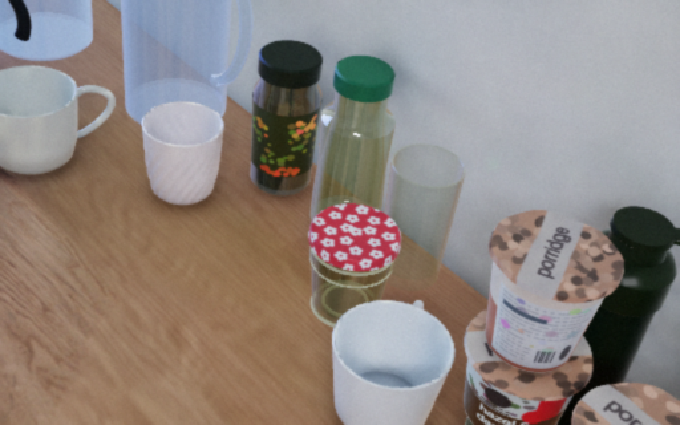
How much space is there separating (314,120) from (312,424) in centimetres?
32.6

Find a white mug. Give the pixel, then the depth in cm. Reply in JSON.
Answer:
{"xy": [52, 138], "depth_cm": 101.2}

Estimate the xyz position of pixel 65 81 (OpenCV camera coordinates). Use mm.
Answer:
(-289, -138, 1052)

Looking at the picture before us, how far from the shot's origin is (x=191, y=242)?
98.5 cm

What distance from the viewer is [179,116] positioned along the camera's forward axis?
1.036 meters

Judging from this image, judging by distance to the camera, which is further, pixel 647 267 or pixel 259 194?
pixel 259 194

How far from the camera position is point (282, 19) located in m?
1.065

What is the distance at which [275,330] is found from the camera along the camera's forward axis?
903 mm

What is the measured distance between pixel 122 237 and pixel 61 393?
0.203m

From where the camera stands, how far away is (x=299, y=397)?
2.768 ft

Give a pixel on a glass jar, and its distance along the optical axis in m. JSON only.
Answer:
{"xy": [359, 229], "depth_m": 0.883}

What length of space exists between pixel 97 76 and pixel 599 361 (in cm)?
71.5

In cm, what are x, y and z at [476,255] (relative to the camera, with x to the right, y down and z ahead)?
(13.1, 4.1, 95.9)

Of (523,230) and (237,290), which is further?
(237,290)

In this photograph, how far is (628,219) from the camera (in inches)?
28.34

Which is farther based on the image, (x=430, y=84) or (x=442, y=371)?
(x=430, y=84)

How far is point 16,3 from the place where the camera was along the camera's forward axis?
113.7 cm

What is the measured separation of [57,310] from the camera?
2.931ft

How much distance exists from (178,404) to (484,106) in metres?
0.366

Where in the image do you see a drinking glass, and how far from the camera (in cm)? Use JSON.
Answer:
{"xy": [424, 242], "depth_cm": 92.4}
